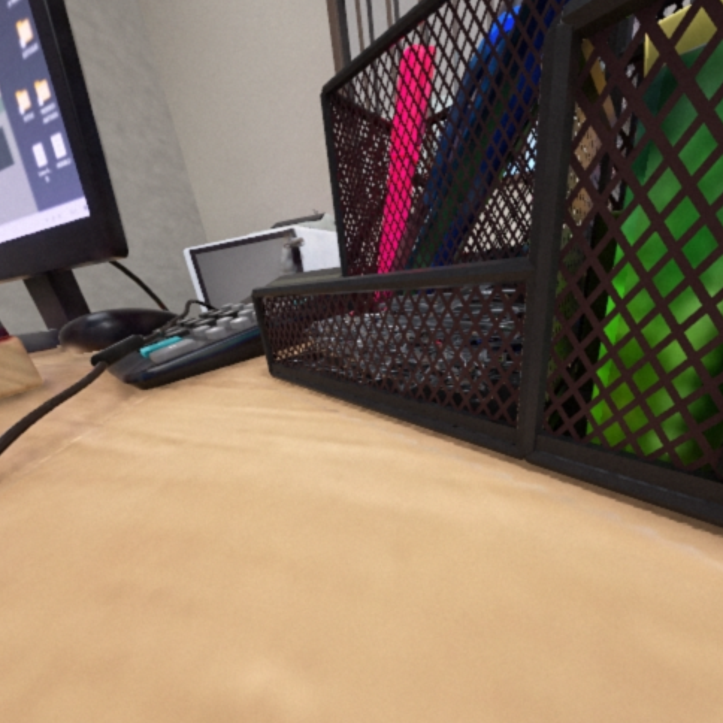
<question>What's the depth to the black cable at x=109, y=356? [cm] Tell me briefly.</question>
<answer>About 11.5cm from the camera.</answer>
<question>Measured from the camera, is the spot at x=88, y=599 farther than the spot at x=311, y=432? Yes or no?</question>
<answer>No.</answer>
<question>how about the spot at x=93, y=459, is it farther than 20cm from the camera
Yes or no?</question>
<answer>No.</answer>
<question>Any idea how far the spot at x=626, y=507 is from the black cable at x=109, y=356? [cm] Answer in a sentence.</question>
<answer>My estimate is 15.9cm.</answer>
